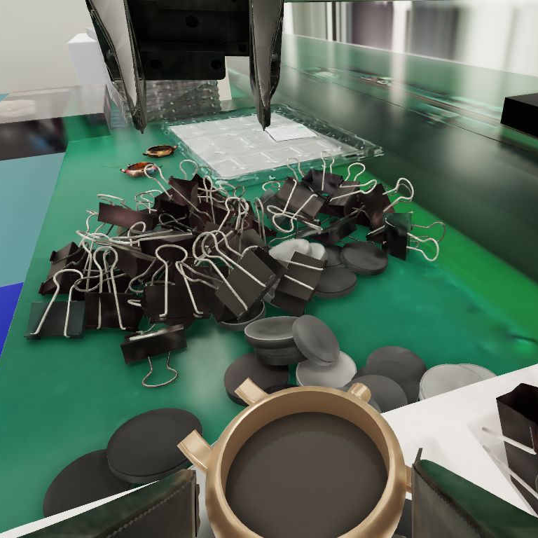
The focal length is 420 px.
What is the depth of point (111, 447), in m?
0.21
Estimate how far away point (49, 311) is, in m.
0.31
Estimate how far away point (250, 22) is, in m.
0.24
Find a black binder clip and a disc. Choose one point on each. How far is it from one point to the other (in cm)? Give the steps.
Black binder clip: at (300, 277), depth ≈ 30.7 cm
Disc: at (281, 332), depth ≈ 27.4 cm
Difference in the image plane ≈ 3.7 cm
Depth difference = 30.7 - 27.4 = 3.3 cm
Straight-line distance = √(difference in the image plane² + depth difference²) = √(3.7² + 3.3²) = 5.0 cm
